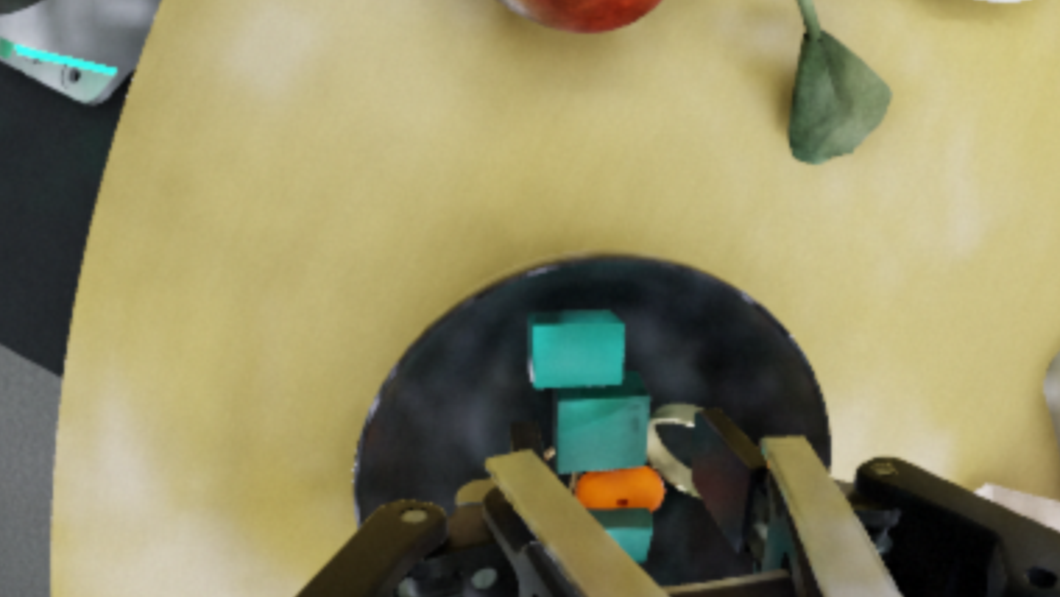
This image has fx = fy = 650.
**How far from the camera would you say the teal block @ (581, 347) is? Roughly is fine.**
9 in

